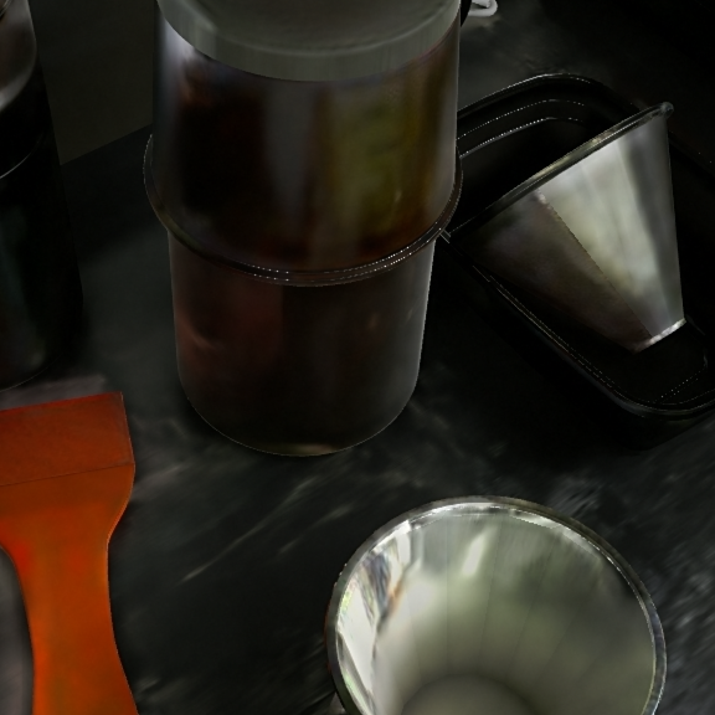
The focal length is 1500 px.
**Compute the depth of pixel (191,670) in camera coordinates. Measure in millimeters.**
Approximately 545 mm

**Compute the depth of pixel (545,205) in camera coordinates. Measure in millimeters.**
Approximately 595 mm

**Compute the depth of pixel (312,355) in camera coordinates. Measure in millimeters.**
Approximately 555 mm

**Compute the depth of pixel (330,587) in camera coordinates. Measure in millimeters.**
Approximately 570 mm

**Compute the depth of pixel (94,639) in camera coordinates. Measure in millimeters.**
Approximately 545 mm

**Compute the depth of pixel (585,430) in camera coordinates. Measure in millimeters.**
Approximately 623 mm

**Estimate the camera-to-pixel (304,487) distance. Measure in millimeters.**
Approximately 598 mm

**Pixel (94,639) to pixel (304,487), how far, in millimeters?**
Approximately 104 mm

